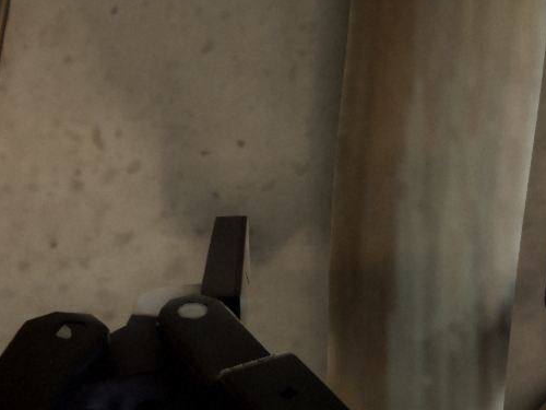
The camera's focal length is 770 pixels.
(1) Tell me the distance from the viewpoint to pixel (129, 86). (Unit: inches) Number only.
Solution: 6.3
(2) Does pixel (274, 376) lie farther from the camera than pixel (114, 69)? Answer yes or no.
Solution: no
(3) Do you think pixel (394, 148) or pixel (143, 197) is closer to the camera?
Solution: pixel (394, 148)
(4) How far are pixel (274, 376) and pixel (245, 178) from each other in inches? Number only.
Solution: 3.1
(5) Along the viewing direction, how far away is pixel (245, 178) in inches? Number only.
Solution: 6.7
(6) distance pixel (114, 69) and pixel (143, 197)
(Unit: inches) Number only.
Solution: 1.1
